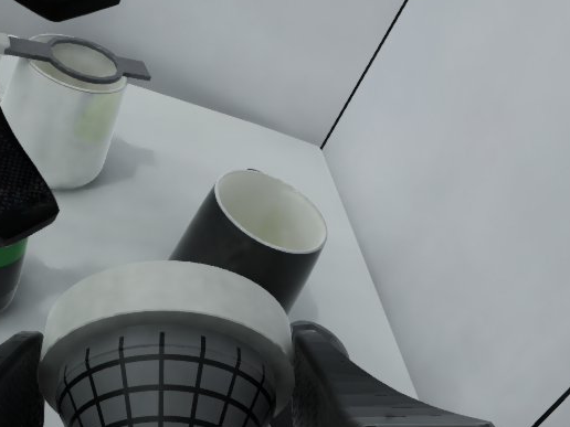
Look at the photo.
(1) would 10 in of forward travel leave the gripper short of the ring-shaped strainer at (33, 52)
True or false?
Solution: true
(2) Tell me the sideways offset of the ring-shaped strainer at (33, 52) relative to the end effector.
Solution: 11.2 cm left
